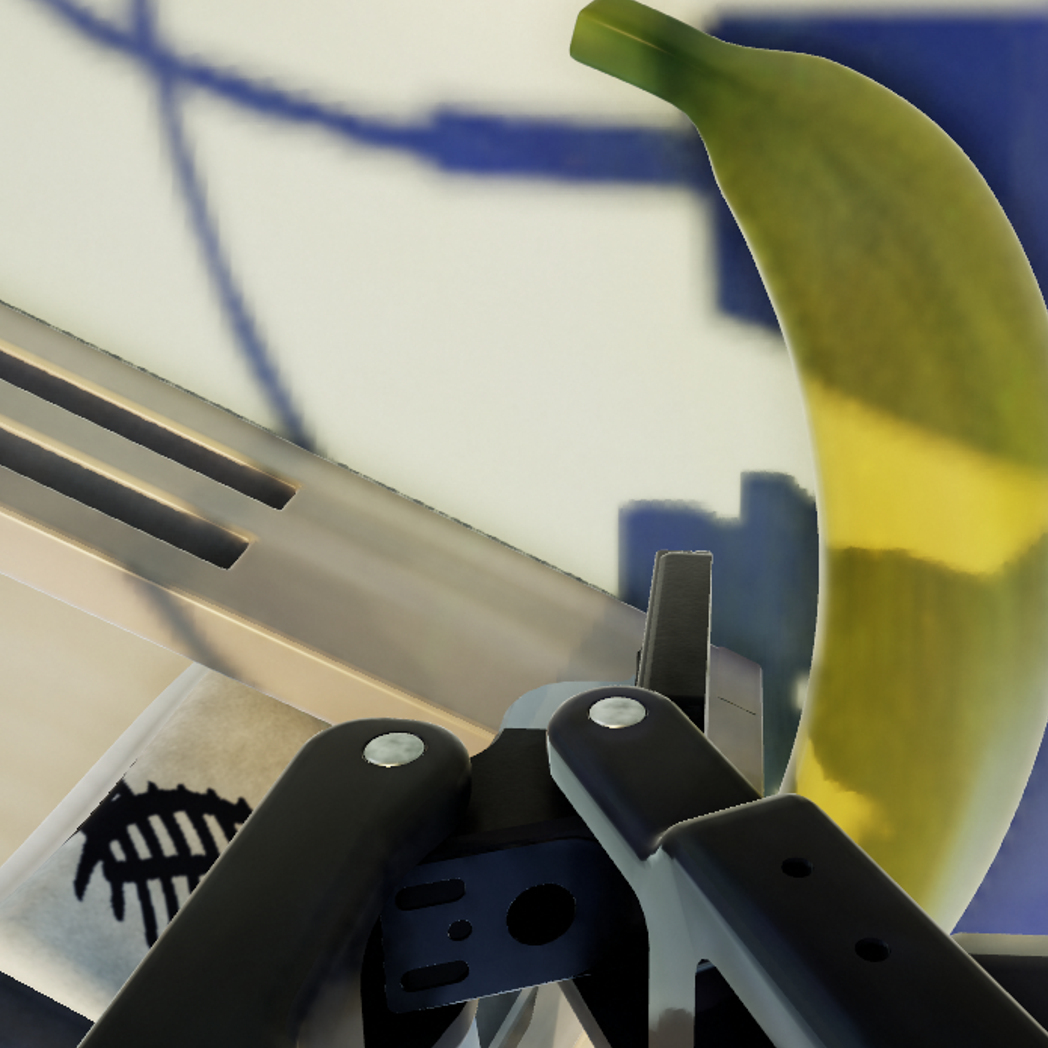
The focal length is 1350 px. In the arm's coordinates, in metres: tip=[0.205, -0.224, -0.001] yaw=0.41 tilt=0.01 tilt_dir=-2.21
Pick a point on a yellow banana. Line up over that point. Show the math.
Yellow banana: pixel (923, 789)
Spot straight below the gripper: (960, 574)
Error right in the image ≈ -0.003 m
Error up in the image ≈ -0.034 m
Image right, in the arm's axes = (cos(yaw), sin(yaw)) = (cos(0.41), sin(0.41)) = (0.917, 0.399)
Image up, in the arm's axes = (-sin(yaw), cos(yaw)) = (-0.399, 0.917)
Move = error right * image right + error up * image up = -0.003 * (0.917, 0.399) + (-0.034) * (-0.399, 0.917) = (0.011, -0.032) m
New position = tip + move = (0.205, -0.224) + (0.011, -0.032) = (0.216, -0.256) m
Distance to move = sqrt(0.011^2 + (-0.032)^2) = 0.034 m
Already lined up (within 0.02 m)? 0.034 >= 0.02, so no
